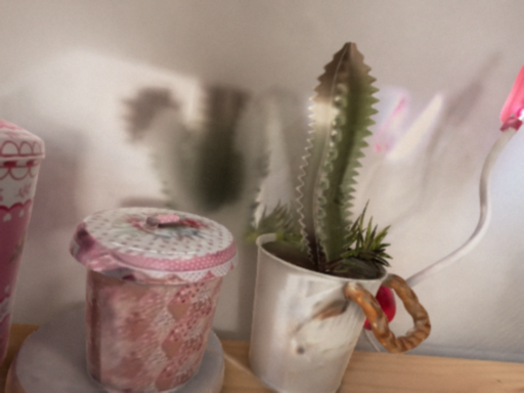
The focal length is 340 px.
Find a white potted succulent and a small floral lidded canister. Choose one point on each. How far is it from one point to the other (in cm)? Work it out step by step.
White potted succulent: pixel (301, 342), depth ≈ 26.9 cm
Small floral lidded canister: pixel (123, 233), depth ≈ 21.9 cm
Difference in the image plane ≈ 15.2 cm
Depth difference = 26.9 − 21.9 = 5.0 cm
Distance = √(difference in the image plane² + depth difference²) = √(15.2² + 5.0²) = 16.0 cm
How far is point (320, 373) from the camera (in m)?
0.277
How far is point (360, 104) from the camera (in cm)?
23.0
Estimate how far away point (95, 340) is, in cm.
22.1
